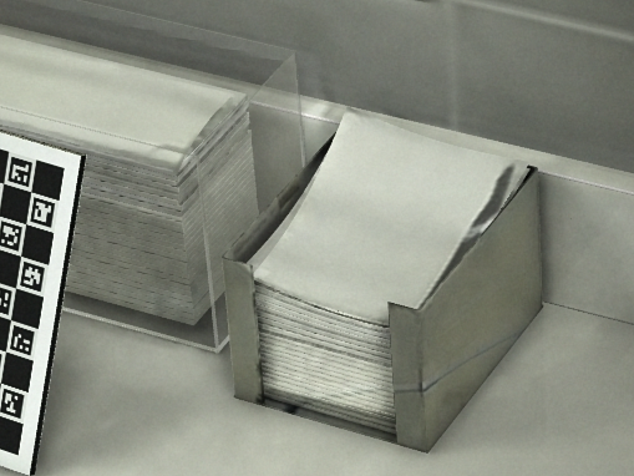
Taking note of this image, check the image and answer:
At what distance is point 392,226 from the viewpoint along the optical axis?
2.277 m

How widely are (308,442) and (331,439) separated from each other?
0.59 inches

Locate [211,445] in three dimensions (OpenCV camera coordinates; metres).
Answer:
(-0.066, 0.129, 2.267)

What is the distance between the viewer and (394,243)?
2.266 metres

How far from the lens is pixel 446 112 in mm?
2345

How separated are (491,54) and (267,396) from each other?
25.7 centimetres

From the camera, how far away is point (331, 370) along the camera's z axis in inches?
88.81

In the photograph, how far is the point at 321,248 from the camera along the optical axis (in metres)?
2.268

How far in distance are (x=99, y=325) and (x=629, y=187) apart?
1.179 ft

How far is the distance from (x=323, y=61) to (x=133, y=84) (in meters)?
0.123

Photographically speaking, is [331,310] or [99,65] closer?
[331,310]

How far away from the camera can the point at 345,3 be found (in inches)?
91.91

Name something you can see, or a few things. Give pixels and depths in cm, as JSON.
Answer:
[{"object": "folded paper towel", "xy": [218, 122], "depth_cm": 233.3}, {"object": "napkin holder", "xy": [429, 357], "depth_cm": 221.2}, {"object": "napkins", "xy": [404, 207], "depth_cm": 228.6}]

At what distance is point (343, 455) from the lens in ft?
7.386

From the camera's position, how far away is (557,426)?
226.1cm

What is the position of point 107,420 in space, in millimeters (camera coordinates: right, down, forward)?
(-131, 114, 2294)
